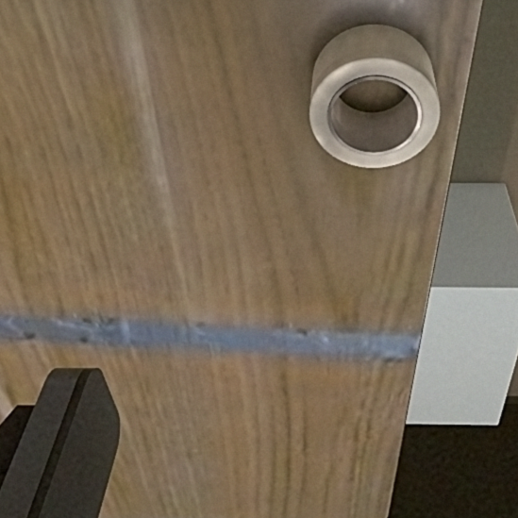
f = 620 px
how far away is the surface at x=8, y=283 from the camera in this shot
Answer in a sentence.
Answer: Measured from the camera, the surface at x=8, y=283 is 277 millimetres away.
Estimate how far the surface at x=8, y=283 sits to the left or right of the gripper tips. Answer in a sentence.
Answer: Seen from the wrist camera, the surface at x=8, y=283 is offset from the fingertips by 148 millimetres left.
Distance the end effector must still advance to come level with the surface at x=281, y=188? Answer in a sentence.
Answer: The forward offset of the surface at x=281, y=188 from the gripper's fingertips along the tool axis is 116 millimetres.
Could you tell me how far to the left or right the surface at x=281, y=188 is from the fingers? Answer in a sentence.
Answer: Taken left-right from the claw, the surface at x=281, y=188 is located 24 millimetres left.
